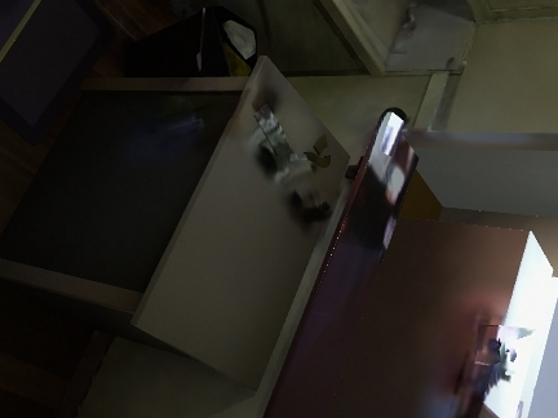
Determine whether the surface at (118, 97) or the surface at (71, 262) is closer to the camera. Depth-wise, of the surface at (118, 97) and the surface at (71, 262), the nearer is the surface at (71, 262).
Determine whether the surface at (264, 112) or the surface at (346, 163) is closer to the camera. Depth-wise, of the surface at (264, 112) and the surface at (346, 163), the nearer is the surface at (264, 112).
Estimate, in the real 3D scene, the distance from the surface at (8, 78) to the surface at (291, 248). I need it in meters. The actual distance between the surface at (8, 78) and the surface at (291, 248) is close to 1.20 m.
At what distance from the camera does the surface at (291, 248) appear? I need it in meters. Measured from the camera, the surface at (291, 248) is 2.54 m away.
I need to know: is the surface at (63, 181) over 5 m from the camera? no
